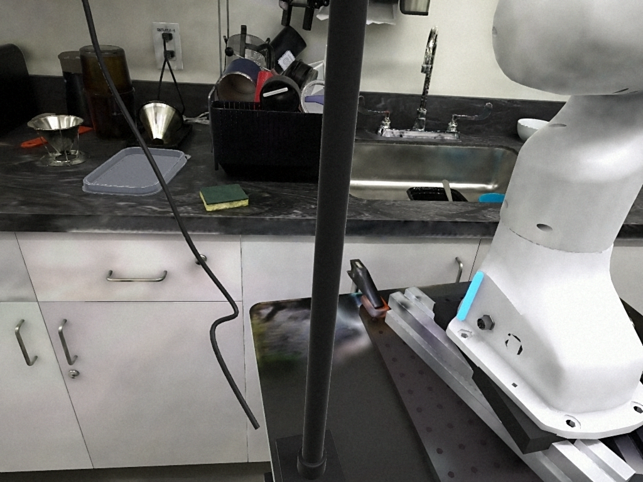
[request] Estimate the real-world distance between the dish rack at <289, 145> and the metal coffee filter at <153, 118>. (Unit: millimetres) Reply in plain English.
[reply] The real-world distance between the dish rack at <289, 145> and the metal coffee filter at <153, 118> is approximately 402 millimetres.
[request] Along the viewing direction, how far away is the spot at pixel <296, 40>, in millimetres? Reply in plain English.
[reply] The camera is separated from the spot at pixel <296, 40> by 1148 millimetres.
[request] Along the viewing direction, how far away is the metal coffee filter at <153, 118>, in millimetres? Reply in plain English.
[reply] Along the camera's viewing axis, the metal coffee filter at <153, 118> is 1062 millimetres out.
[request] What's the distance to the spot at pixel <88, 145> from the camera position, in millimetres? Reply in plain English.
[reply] The estimated depth of the spot at pixel <88, 145> from the camera is 1060 millimetres.
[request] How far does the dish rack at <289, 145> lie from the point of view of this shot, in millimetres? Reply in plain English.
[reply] From the look of it, the dish rack at <289, 145> is 880 millimetres from the camera.
